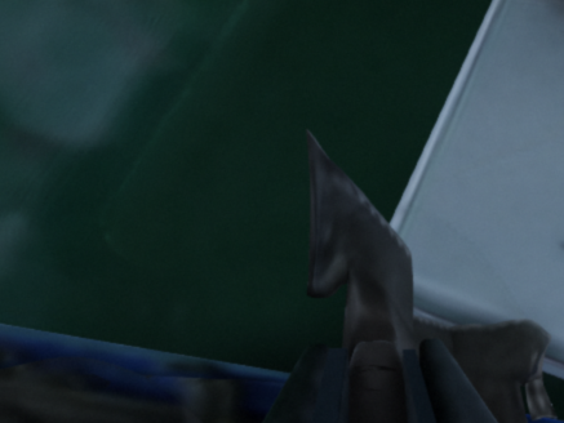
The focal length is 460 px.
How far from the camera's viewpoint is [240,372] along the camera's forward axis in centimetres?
26.0

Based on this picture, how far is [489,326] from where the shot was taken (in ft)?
0.667

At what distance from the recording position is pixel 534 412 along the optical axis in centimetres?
18.3

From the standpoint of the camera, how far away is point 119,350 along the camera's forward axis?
0.928 feet

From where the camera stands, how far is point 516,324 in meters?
0.200

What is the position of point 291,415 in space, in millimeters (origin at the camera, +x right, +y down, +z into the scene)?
(1, 23, 49)

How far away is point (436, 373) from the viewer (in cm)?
5.6

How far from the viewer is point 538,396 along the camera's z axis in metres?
0.185

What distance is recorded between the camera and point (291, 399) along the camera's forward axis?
0.174ft

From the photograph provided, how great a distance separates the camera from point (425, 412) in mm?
48
